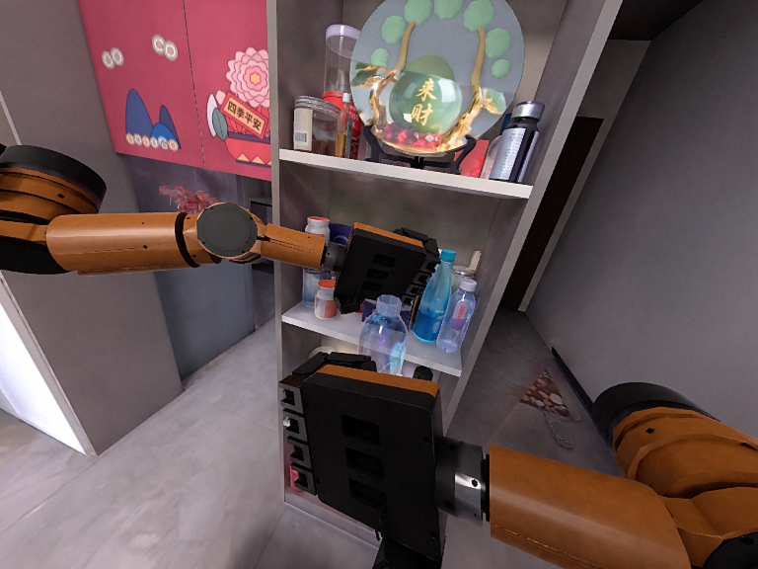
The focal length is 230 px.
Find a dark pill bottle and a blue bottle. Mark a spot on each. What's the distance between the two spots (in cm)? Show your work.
Dark pill bottle: at (521, 128), depth ≈ 34.8 cm
Blue bottle: at (440, 292), depth ≈ 50.6 cm
Offset across the image ≈ 26.6 cm
Depth offset = 50.6 - 34.8 = 15.8 cm
Distance = √(offset across the image² + depth offset²) = √(26.6² + 15.8²) = 30.9 cm
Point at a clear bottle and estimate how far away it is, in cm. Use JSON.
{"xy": [458, 301], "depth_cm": 48.6}
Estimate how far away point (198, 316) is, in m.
1.325
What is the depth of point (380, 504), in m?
0.194
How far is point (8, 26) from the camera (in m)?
0.559
